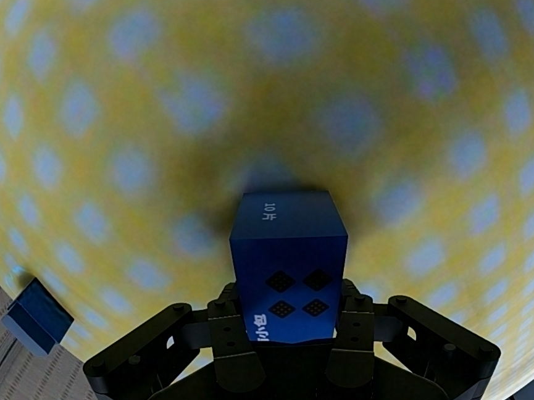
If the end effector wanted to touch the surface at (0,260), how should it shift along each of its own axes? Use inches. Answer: left 13.6, down 0.5 and forward 0.8
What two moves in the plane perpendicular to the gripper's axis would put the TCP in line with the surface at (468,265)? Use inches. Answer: right 5.8 and up 0.1
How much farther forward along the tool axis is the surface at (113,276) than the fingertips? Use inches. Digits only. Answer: 0.8
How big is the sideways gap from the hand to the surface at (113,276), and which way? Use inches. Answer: left 5.4
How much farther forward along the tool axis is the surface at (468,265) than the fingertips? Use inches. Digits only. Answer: 0.8
